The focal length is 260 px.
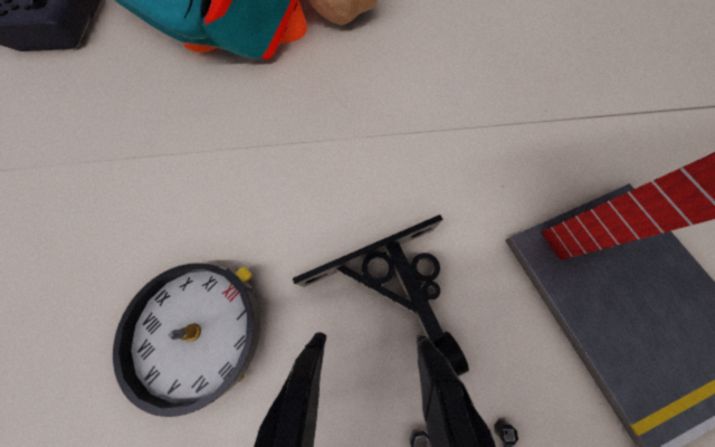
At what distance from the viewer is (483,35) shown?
0.942 ft

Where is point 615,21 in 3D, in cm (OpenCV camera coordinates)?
(27.9, -21.8, 28.6)

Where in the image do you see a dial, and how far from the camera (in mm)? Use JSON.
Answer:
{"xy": [167, 341], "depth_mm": 187}

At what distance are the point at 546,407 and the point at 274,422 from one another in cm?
18.9

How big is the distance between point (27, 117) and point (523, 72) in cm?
51.7

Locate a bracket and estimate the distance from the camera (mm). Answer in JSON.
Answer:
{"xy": [396, 250], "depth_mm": 194}

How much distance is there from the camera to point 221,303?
194 mm

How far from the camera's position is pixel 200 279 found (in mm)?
200

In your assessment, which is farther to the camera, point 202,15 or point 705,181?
point 202,15

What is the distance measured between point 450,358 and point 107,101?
40.3 centimetres

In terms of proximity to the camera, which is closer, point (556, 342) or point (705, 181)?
point (705, 181)

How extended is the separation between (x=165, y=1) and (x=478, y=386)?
1.290ft

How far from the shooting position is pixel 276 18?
25.7cm

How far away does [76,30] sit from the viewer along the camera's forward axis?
296 mm

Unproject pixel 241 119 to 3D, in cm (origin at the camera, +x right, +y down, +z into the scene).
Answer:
(-11.6, -10.5, 26.4)

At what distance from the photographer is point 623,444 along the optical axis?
170mm

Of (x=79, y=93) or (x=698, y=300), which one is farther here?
(x=79, y=93)

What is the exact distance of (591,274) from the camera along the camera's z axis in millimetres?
193

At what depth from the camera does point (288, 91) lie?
27.3 centimetres
